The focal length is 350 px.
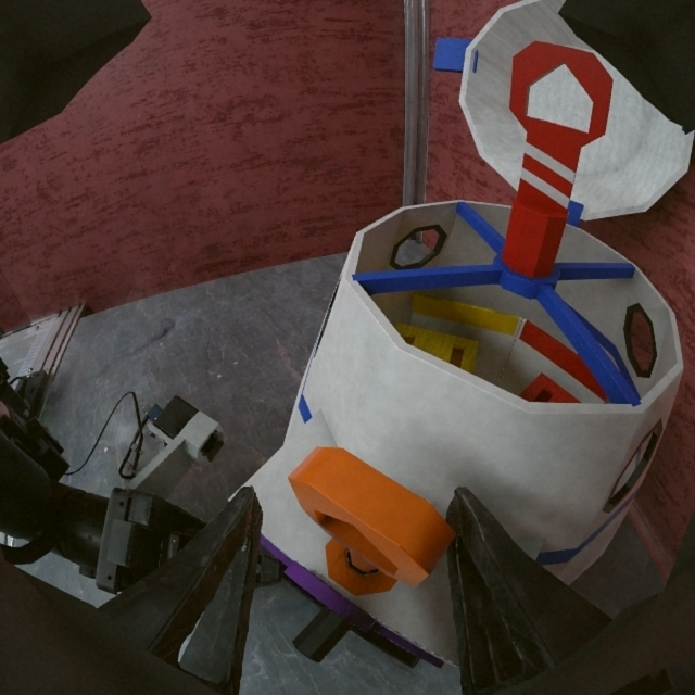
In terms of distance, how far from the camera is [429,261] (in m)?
0.270

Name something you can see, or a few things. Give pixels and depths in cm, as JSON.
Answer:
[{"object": "red handle", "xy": [534, 202], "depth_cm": 12.9}]

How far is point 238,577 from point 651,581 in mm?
397

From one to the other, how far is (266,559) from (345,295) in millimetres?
169

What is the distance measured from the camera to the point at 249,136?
0.492 meters

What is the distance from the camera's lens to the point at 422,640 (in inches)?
3.65

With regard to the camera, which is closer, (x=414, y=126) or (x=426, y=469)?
(x=426, y=469)

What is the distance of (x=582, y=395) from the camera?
0.249m

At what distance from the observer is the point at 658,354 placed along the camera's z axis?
0.145 meters

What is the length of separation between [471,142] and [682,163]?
0.360m

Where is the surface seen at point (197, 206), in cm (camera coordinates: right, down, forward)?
(-27.2, -25.4, 54.8)

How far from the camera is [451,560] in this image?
85 millimetres

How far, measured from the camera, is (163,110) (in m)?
0.411

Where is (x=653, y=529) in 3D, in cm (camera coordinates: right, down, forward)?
(34.4, 20.5, 24.0)

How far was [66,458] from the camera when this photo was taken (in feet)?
1.074

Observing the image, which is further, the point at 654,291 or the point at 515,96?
the point at 654,291

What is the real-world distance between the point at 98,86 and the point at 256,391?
561 mm

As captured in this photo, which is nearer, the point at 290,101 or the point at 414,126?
the point at 290,101
